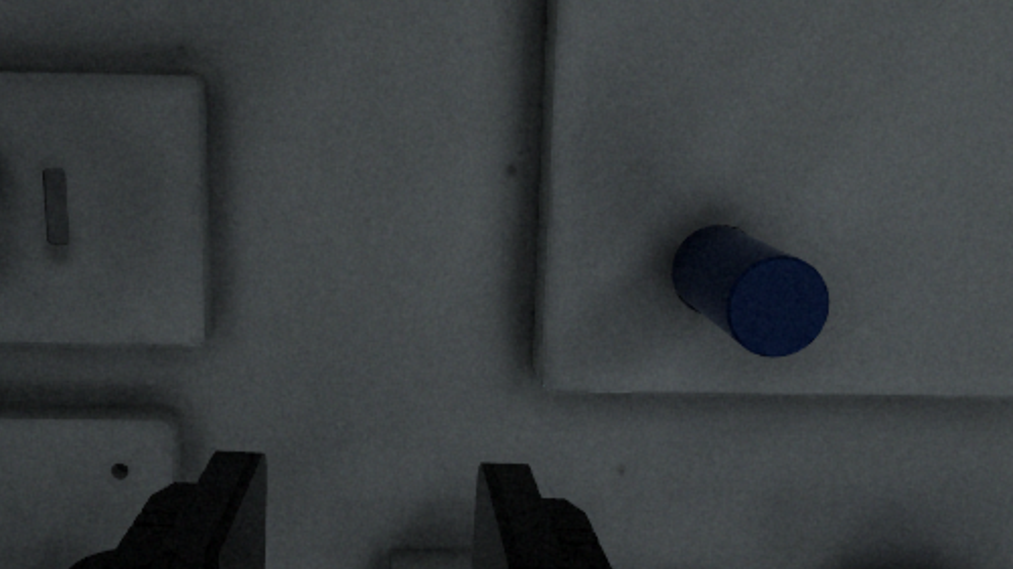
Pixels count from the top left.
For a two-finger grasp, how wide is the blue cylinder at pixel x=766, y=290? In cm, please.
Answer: 1.7
